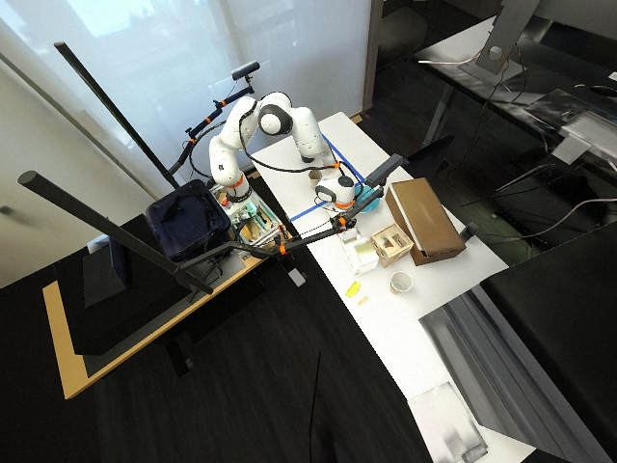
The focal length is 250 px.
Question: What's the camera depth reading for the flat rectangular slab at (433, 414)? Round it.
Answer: Roughly 95 cm.

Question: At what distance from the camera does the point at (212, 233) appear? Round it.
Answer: I'd estimate 111 cm.

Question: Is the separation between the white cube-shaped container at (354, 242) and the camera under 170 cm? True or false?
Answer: true

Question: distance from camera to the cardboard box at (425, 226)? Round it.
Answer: Maybe 118 cm.

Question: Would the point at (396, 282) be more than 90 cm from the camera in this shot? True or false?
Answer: true

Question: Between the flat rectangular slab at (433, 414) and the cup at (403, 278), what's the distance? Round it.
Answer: They're about 52 cm apart.

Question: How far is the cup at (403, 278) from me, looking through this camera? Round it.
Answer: Somewhere near 115 cm.

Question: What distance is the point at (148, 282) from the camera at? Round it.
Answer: Roughly 113 cm from the viewpoint.

